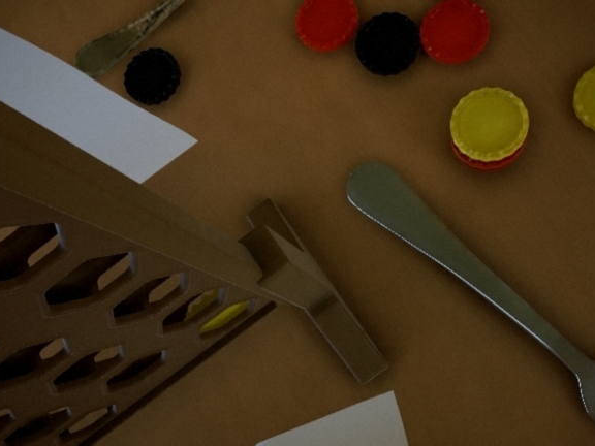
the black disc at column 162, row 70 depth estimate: 0.366 m.
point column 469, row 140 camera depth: 0.292 m.
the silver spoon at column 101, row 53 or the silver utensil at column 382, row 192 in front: The silver utensil.
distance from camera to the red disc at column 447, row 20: 0.329 m.
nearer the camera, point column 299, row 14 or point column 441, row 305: Point column 441, row 305.
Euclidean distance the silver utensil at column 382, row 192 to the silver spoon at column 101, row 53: 0.184 m.
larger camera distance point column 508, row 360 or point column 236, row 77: Point column 236, row 77.
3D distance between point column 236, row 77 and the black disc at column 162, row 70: 0.042 m.
